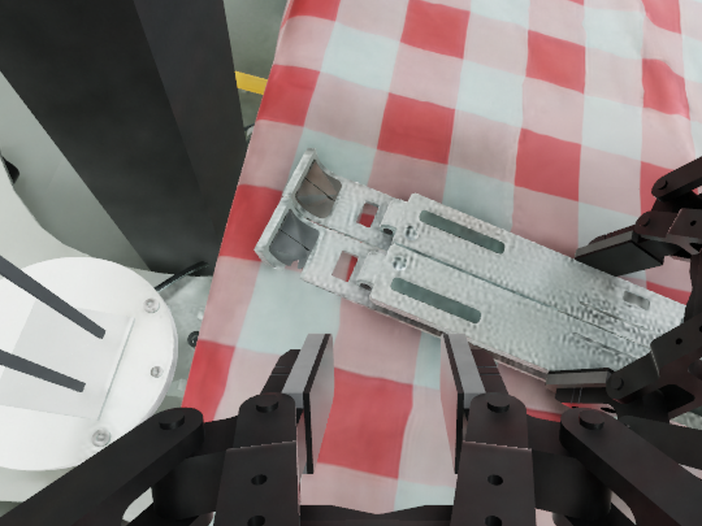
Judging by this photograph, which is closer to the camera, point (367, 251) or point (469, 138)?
point (367, 251)

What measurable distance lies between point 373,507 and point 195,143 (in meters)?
0.41

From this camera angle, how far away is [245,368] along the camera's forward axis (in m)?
0.23

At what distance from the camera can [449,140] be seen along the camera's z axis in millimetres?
285

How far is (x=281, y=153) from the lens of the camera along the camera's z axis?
27.1cm

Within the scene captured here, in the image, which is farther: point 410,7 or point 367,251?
point 410,7

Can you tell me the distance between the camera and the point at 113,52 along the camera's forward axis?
39.3cm

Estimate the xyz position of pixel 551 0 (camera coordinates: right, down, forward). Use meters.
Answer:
(0.140, -0.183, 0.342)

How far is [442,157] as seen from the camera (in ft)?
0.92

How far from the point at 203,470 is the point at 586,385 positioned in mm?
162

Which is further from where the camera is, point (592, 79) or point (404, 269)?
point (592, 79)

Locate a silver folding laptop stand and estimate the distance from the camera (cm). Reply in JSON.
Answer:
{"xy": [407, 264], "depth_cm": 24.3}

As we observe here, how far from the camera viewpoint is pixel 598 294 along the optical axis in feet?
0.81

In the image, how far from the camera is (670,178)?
0.22m

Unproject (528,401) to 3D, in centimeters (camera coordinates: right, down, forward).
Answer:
(8.5, 6.6, 23.9)

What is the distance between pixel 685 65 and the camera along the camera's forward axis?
33.2 centimetres

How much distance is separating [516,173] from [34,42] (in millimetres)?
367
